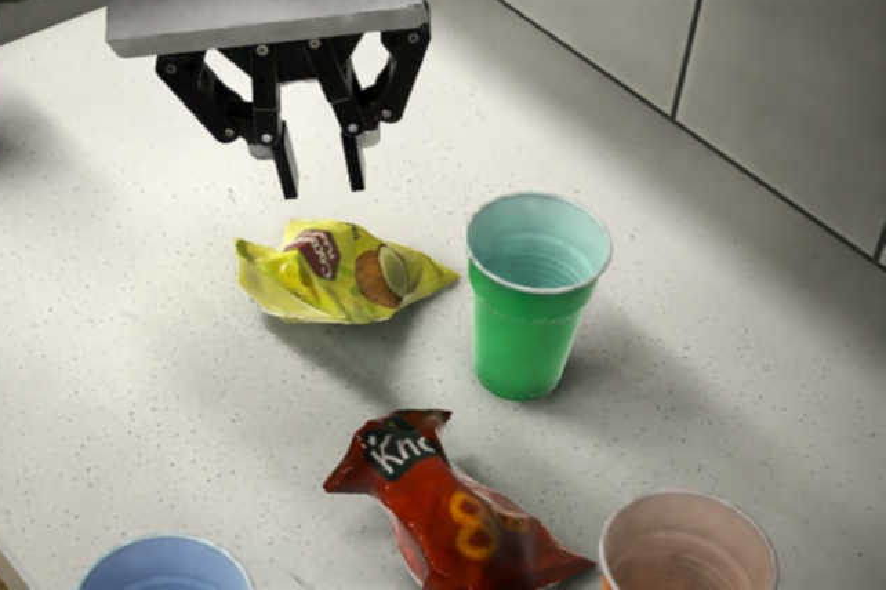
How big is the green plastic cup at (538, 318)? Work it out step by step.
Real size ≈ 13.5 cm
Endpoints: (538, 191), (538, 398)
Size in pixels = 398 - 191 = 207 px
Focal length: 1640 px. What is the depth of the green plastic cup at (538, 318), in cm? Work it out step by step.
Distance = focal length · real size / size in pixels = 1640 · 13.5 / 207 = 107.0 cm
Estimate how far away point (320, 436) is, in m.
1.047
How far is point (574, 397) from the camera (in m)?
1.081
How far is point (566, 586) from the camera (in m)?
0.972
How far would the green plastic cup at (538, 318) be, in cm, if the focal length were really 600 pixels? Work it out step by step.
Distance = focal length · real size / size in pixels = 600 · 13.5 / 207 = 39.1 cm
